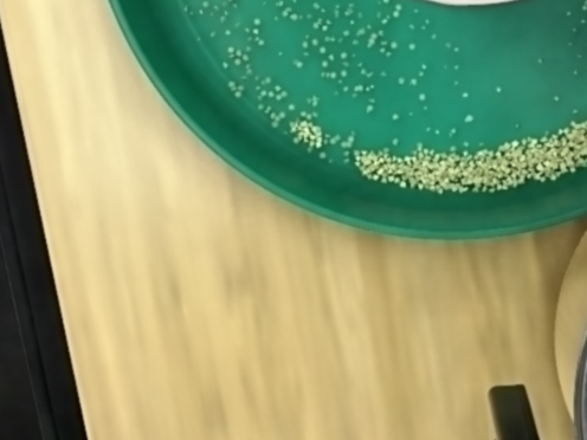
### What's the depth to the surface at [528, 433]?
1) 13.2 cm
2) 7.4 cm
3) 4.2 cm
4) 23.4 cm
1) 13.2 cm

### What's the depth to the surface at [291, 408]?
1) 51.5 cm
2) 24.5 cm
2) 24.5 cm

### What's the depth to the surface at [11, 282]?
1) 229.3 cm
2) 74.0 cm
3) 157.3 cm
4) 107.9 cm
4) 107.9 cm

